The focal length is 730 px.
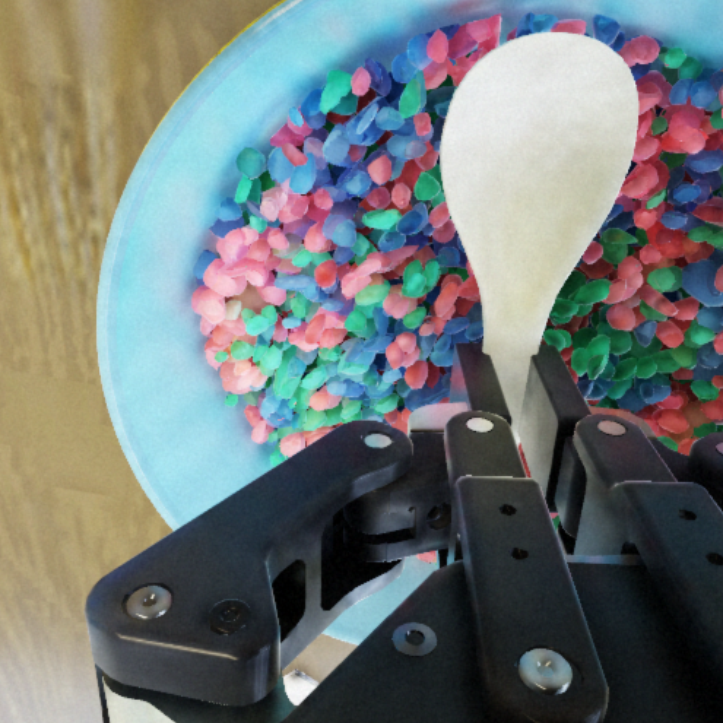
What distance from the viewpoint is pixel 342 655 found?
312 mm

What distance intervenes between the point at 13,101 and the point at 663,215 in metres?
0.164

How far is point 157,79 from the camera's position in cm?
19.0

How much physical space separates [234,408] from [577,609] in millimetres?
129

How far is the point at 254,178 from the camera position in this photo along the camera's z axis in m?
0.161

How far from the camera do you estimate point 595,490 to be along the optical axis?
0.381 ft

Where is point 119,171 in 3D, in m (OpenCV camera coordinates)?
(-0.066, -0.052, 0.203)

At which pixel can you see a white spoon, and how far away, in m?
[554, 132], 0.146 m

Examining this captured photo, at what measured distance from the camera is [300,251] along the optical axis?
16.8 cm

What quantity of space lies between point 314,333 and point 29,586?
0.638 ft

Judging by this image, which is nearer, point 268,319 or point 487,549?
point 487,549

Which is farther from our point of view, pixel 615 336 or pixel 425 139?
pixel 615 336

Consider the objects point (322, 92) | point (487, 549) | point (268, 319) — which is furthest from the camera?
point (268, 319)

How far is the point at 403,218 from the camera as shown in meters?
0.158

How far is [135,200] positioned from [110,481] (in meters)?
0.155

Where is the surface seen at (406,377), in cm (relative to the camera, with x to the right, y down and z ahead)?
(1.1, 0.4, 18.1)

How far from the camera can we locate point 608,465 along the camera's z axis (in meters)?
0.115

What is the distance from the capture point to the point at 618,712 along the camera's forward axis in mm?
76
